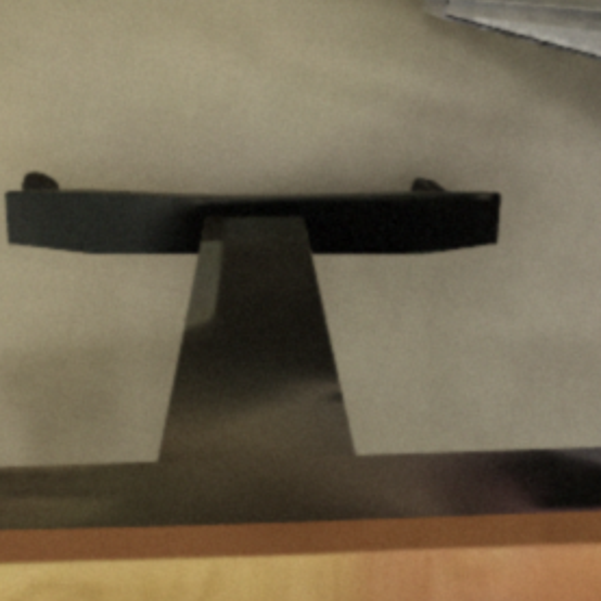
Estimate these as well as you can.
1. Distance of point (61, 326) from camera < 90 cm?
No
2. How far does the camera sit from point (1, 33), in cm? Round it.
121 cm
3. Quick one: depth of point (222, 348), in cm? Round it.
79 cm
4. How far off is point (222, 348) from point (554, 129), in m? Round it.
0.72 m
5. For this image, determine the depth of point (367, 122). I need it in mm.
1280 mm
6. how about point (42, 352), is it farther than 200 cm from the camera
No
